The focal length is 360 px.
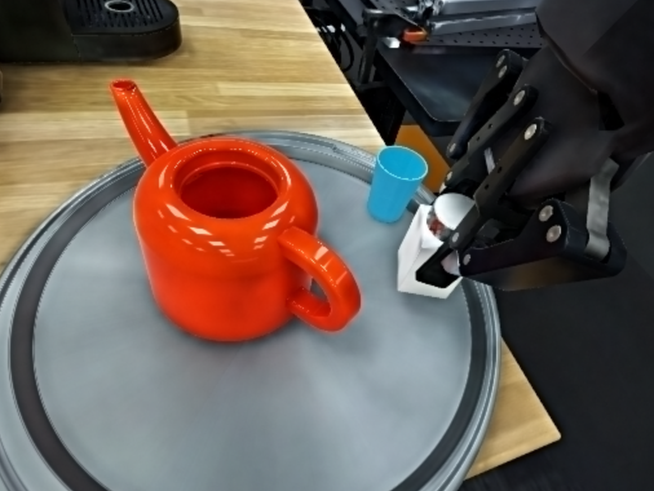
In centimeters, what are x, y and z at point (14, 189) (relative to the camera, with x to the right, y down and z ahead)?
(-23.2, -4.0, 28.1)

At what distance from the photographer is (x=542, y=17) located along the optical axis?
12.6 cm

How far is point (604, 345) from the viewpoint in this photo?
1.168 meters

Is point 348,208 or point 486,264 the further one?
point 348,208

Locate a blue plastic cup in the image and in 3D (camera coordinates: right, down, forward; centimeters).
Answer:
[389, 189], at (5.0, -4.2, 28.5)

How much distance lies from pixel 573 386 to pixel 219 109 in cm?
125.0

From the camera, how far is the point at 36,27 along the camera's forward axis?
365mm

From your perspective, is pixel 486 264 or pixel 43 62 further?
pixel 43 62

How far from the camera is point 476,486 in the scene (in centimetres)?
83.0

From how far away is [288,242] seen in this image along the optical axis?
17.8cm

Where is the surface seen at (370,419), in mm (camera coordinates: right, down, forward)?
(27, 107, 206)

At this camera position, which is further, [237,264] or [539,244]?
[237,264]

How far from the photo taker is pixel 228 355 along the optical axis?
0.720ft

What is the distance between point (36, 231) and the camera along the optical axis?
0.245 meters

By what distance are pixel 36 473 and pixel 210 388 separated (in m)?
0.082

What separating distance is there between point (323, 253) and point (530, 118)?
0.108 metres

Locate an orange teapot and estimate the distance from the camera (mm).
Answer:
[220, 242], 172 mm

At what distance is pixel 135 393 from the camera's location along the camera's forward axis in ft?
0.650

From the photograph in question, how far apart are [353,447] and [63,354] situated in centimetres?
17.5
